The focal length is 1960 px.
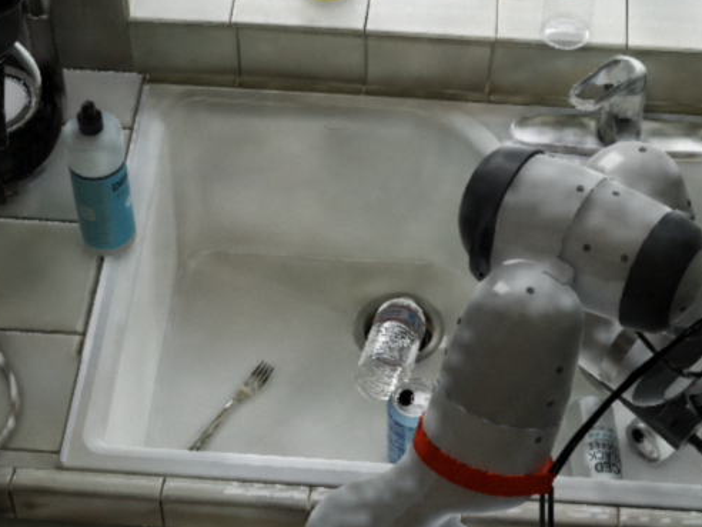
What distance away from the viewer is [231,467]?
200.9 centimetres

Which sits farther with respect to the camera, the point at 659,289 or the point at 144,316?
the point at 144,316

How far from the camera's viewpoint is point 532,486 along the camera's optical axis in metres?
1.60

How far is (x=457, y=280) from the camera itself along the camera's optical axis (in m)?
2.48

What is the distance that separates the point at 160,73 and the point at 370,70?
0.26 metres

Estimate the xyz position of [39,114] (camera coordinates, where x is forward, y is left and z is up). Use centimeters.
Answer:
(226.1, 35.9, 17.1)

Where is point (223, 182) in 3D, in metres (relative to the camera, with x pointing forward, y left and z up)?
(2.437, 0.159, 0.101)

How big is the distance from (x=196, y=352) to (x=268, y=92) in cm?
33.3

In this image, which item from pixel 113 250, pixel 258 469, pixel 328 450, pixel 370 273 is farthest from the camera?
pixel 370 273

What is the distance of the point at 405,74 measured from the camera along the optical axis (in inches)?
91.98

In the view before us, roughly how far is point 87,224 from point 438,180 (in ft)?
1.53

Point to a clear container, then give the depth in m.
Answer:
(378, 379), 2.299 m

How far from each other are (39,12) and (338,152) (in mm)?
415

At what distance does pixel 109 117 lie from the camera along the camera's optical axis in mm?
2081

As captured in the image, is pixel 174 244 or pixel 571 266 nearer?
pixel 571 266

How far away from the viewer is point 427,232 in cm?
246.3

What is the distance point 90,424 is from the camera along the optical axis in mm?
2046

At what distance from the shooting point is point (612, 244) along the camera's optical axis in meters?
1.58
